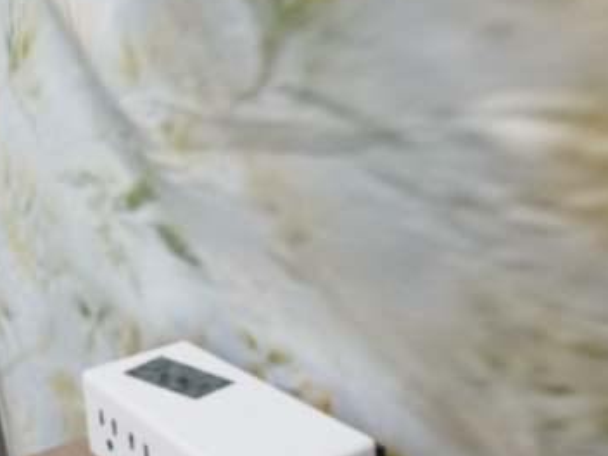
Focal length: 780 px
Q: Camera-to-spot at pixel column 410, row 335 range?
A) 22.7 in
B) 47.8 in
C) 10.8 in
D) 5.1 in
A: C
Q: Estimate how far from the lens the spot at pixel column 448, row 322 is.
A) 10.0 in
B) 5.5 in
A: A
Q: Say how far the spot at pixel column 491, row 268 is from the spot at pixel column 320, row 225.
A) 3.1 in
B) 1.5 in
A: A
